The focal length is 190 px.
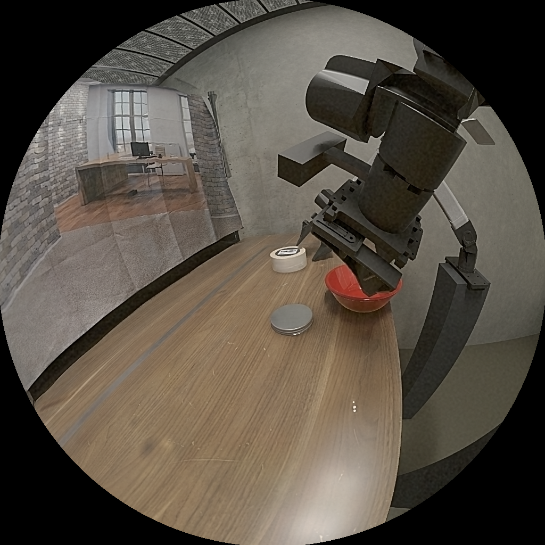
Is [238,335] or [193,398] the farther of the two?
[238,335]

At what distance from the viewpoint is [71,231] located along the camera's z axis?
288mm

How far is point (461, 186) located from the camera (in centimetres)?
54.6

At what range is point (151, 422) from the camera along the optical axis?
0.579 feet

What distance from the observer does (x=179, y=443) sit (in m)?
0.15

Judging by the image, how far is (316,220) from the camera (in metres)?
0.17

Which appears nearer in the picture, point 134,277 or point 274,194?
point 134,277

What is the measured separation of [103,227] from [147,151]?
319 mm

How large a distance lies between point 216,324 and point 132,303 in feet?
1.24

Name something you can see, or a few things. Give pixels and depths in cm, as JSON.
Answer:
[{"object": "silver jar lid", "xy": [297, 315], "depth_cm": 35.7}, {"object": "cream tape roll", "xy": [291, 257], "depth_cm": 55.9}]

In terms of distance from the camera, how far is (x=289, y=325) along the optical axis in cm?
33.4

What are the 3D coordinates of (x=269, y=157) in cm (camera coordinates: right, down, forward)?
(-1.9, -63.9, 91.5)

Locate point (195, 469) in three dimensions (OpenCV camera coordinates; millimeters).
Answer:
(-91, 231, 121)

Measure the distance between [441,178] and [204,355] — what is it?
400mm

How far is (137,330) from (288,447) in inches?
18.41

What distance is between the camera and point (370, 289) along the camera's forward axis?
206mm

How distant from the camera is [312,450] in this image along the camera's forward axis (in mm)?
140

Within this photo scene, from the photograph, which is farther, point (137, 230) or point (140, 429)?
point (137, 230)
